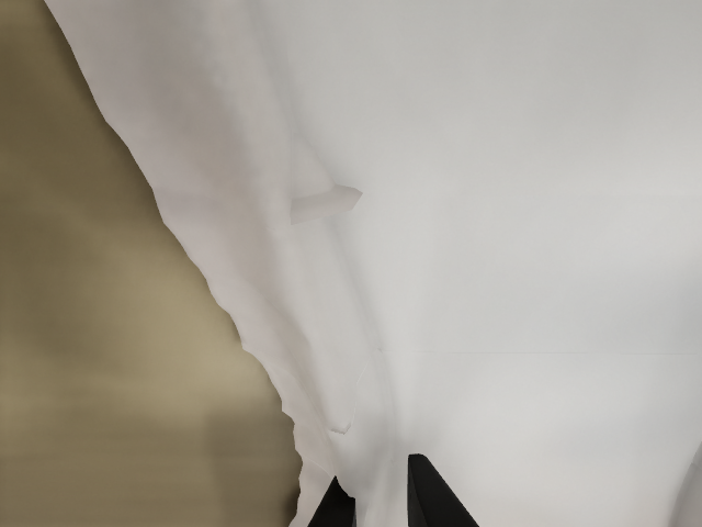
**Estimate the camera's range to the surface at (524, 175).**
0.083m.

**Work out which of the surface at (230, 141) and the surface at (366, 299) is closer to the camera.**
The surface at (230, 141).

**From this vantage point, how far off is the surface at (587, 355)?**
0.099m.

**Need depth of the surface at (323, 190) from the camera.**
0.082m.

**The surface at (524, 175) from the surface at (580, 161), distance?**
0.008m.

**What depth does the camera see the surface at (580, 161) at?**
0.082m.

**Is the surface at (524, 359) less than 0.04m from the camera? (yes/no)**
No.

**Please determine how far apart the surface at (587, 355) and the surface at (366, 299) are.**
0.039m.

